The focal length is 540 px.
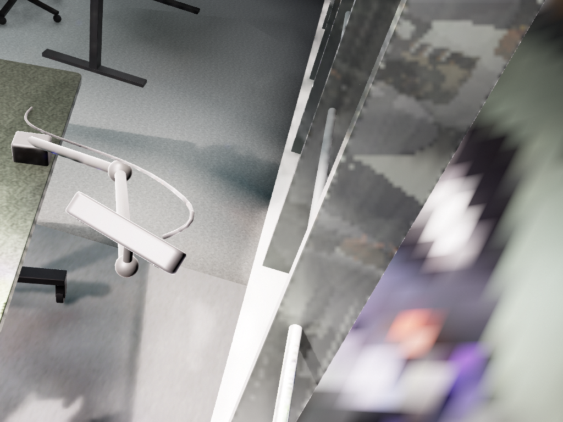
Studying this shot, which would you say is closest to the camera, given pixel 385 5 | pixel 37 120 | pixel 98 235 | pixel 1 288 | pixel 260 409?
pixel 1 288

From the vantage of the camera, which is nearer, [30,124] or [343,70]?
[30,124]

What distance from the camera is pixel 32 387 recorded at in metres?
1.906

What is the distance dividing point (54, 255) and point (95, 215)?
1792 millimetres

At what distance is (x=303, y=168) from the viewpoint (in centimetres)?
217.4

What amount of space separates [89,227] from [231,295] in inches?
28.88

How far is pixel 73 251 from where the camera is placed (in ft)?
7.789

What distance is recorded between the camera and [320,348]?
1288 millimetres

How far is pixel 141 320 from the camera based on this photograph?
2211 mm

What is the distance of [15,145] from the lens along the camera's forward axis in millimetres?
1255

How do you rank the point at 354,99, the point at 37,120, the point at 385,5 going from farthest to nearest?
the point at 354,99
the point at 385,5
the point at 37,120

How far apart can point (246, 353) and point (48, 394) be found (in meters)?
0.751

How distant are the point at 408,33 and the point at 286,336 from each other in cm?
77.0

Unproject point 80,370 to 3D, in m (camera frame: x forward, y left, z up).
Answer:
(1.996, 0.745, -0.590)

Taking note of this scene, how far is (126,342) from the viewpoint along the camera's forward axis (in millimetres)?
2125

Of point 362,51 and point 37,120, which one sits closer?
point 37,120

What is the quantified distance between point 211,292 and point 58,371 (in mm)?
704

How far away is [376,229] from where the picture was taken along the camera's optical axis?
102.1 centimetres

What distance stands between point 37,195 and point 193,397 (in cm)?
111.3

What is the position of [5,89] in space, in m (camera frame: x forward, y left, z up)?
(1.475, 0.757, 0.334)

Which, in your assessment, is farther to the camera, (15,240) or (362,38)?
(362,38)

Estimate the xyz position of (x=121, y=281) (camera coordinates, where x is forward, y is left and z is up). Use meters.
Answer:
(2.327, 0.690, -0.303)

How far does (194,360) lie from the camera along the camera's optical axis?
2.141 m
